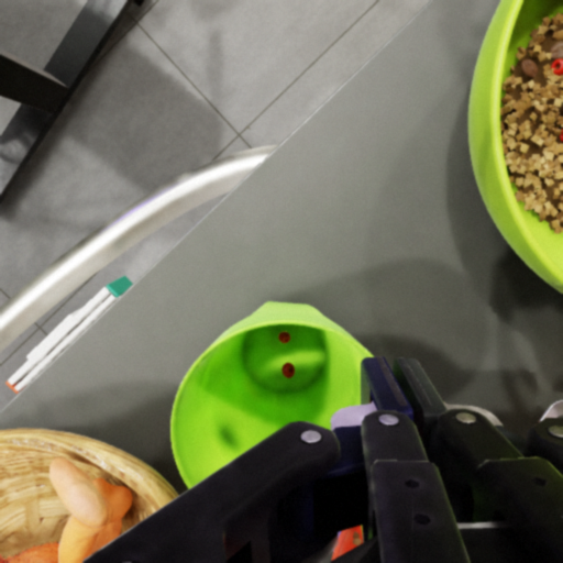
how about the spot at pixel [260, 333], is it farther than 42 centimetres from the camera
no
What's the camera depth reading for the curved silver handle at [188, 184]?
37.0 centimetres
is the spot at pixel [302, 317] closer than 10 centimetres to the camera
no
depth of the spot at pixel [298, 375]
30.7 centimetres
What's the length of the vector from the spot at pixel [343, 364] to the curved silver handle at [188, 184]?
17.4 centimetres
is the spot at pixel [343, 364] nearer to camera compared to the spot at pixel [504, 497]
no
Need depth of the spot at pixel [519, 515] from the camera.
8.5 centimetres
